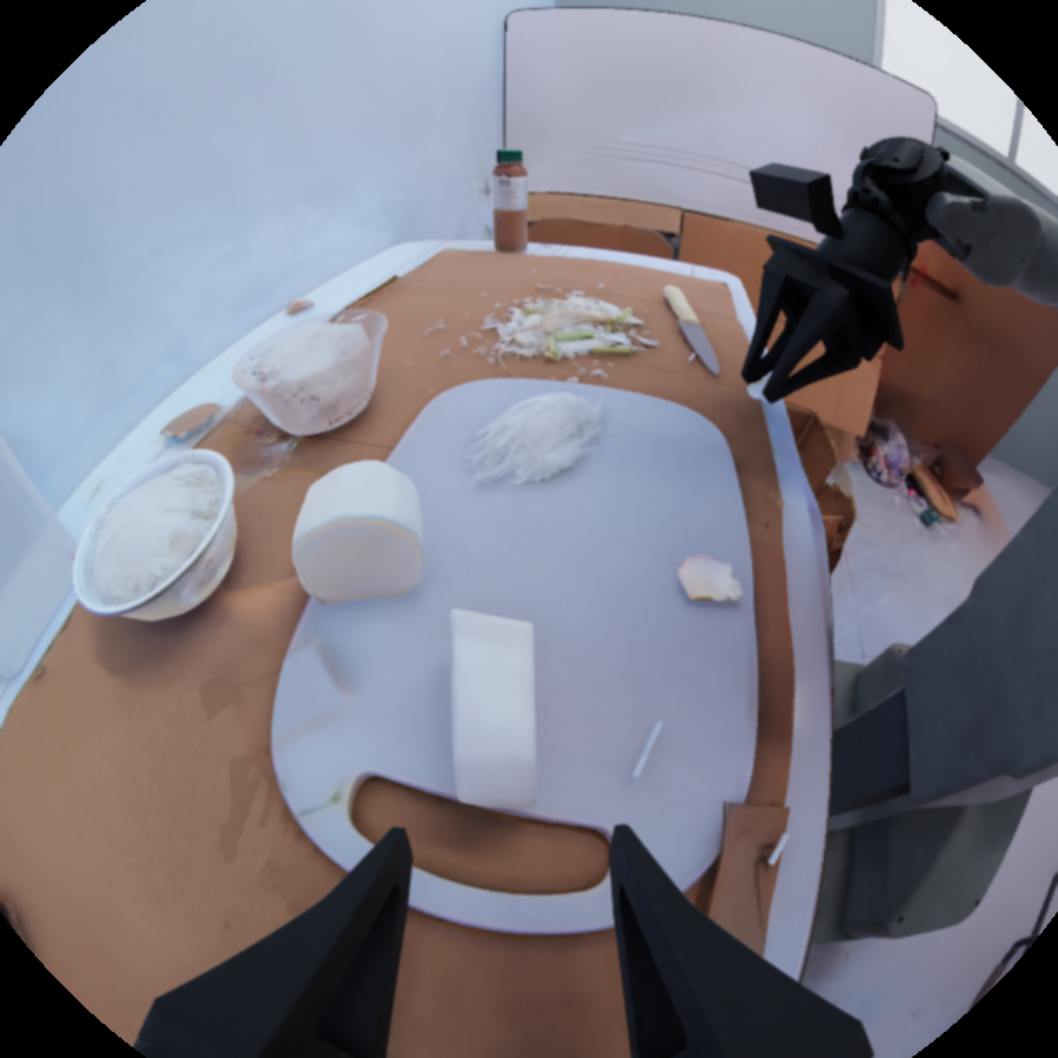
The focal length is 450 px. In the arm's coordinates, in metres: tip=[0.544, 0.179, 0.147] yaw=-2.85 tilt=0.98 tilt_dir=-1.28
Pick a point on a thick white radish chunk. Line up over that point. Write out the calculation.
Thick white radish chunk: pixel (504, 644)
Spot straight below the gripper: (515, 845)
Error right in the picture ≈ -0.003 m
Error up in the picture ≈ 0.057 m
Picture right, in the arm's axes = (cos(yaw), sin(yaw)) = (cos(-2.85), sin(-2.85)) = (-0.958, -0.287)
Picture up, in the arm's axes = (-sin(yaw), cos(yaw)) = (0.287, -0.958)
Move = error right × picture right + error up × picture up = -0.003 × (-0.958, -0.287) + 0.057 × (0.287, -0.958) = (0.019, -0.054) m
New position = tip + move = (0.544, 0.179) + (0.019, -0.054) = (0.563, 0.125) m
Length of the move = √(0.019² + (-0.054)²) = 0.057 m
Already lined up (within 0.02 m)? 0.057 ≥ 0.02, so no
